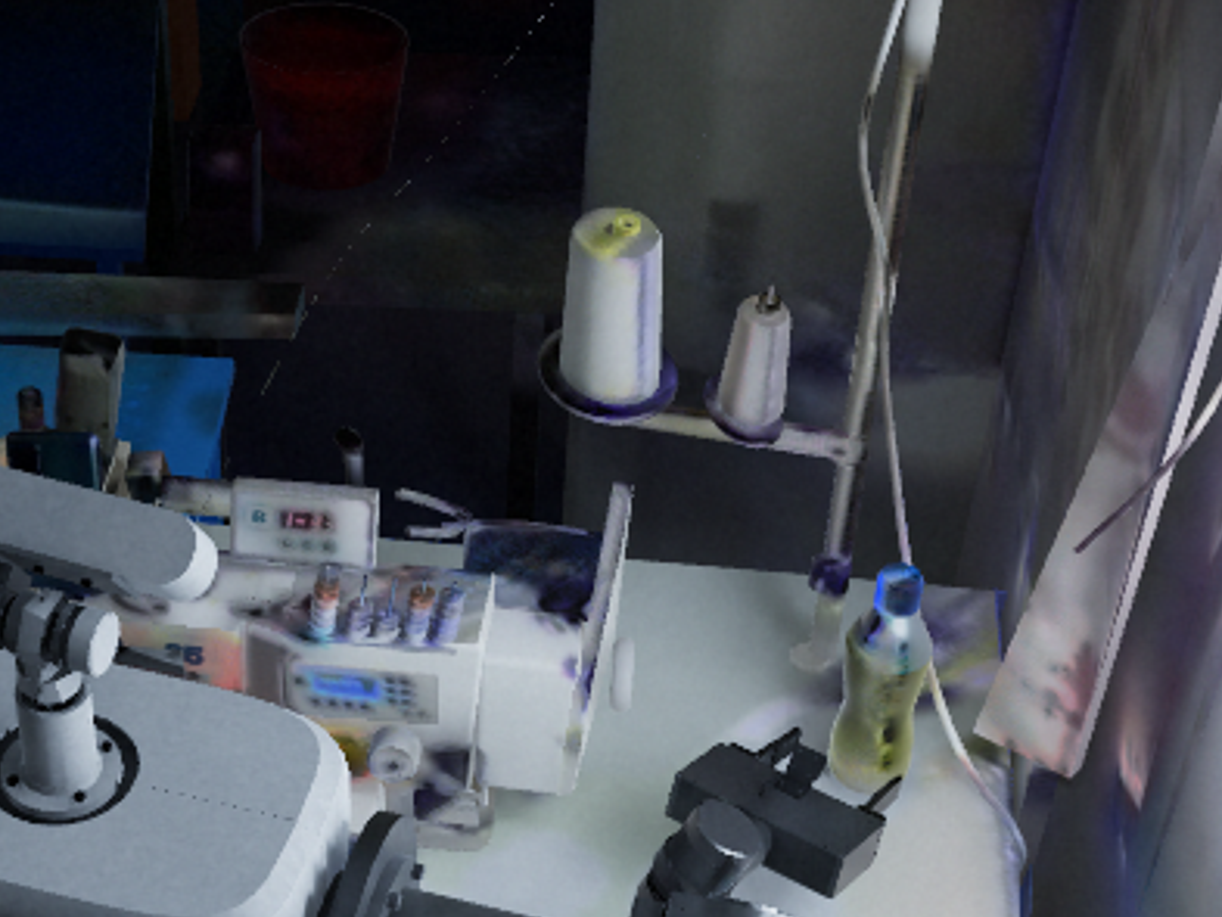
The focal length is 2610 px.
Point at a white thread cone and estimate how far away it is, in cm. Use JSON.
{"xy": [604, 268], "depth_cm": 230.4}
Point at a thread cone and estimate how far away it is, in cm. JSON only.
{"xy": [766, 334], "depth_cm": 231.3}
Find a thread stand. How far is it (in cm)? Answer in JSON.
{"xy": [897, 184], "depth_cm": 220.8}
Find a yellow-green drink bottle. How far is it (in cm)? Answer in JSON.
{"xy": [859, 750], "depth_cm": 239.1}
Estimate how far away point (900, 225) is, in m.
2.233
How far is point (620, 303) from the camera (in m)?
2.323
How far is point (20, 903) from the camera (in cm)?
145.6
